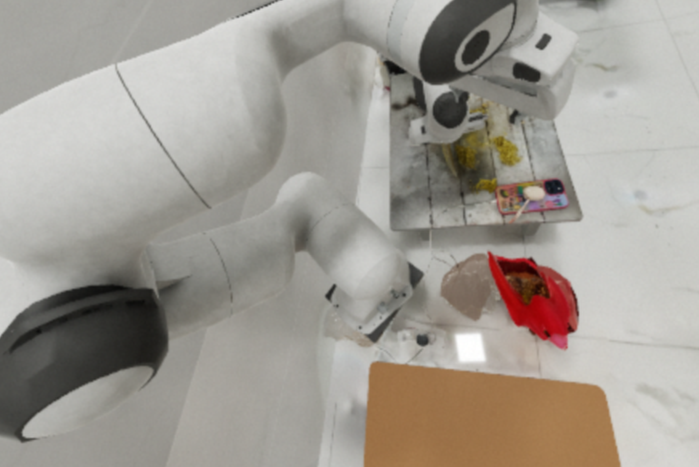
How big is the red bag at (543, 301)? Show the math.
Physical size ≈ 25.3 cm
Opposite edges: (492, 273), (578, 321)
Apparent size = √((578 − 492)² + (321 − 273)²) = 98 px
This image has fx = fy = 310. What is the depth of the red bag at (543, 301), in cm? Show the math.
Distance = focal length × physical size ÷ apparent size = 310 × 25.3 ÷ 98 = 80.0 cm
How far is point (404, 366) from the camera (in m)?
0.68
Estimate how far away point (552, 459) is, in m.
0.55
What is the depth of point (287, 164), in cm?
80.0
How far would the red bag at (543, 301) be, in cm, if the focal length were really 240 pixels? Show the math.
Distance = focal length × physical size ÷ apparent size = 240 × 25.3 ÷ 98 = 62.0 cm
